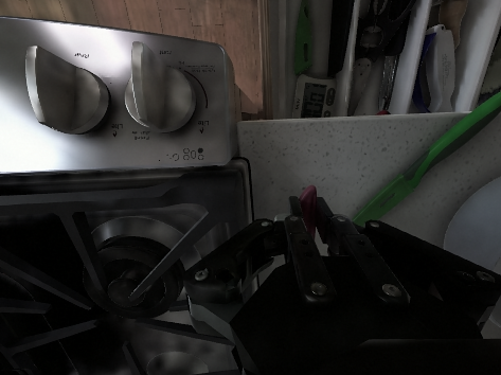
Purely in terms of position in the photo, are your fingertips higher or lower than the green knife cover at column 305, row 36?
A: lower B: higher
A
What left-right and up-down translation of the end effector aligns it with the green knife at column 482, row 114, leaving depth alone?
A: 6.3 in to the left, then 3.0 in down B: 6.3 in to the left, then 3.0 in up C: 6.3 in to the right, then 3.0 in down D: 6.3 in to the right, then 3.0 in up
D
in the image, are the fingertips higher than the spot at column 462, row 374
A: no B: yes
B
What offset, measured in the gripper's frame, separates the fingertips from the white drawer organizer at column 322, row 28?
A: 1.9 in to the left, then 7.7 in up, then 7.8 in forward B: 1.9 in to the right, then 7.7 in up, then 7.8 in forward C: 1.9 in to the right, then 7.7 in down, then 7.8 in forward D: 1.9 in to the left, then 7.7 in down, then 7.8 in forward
B
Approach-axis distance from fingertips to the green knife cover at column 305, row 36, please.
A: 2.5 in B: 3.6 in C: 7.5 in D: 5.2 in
C
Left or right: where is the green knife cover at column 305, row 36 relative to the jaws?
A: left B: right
B
